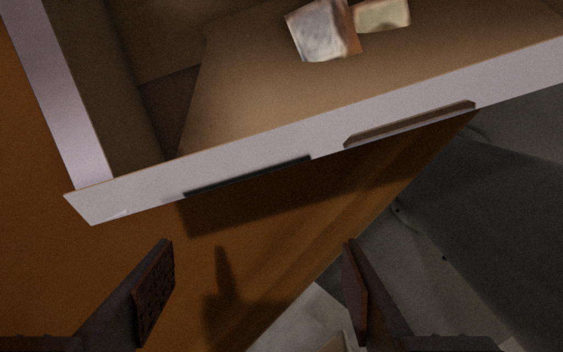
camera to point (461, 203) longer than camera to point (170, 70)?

yes

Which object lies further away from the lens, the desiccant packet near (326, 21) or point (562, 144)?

point (562, 144)

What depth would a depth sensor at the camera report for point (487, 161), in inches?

~15.7 inches

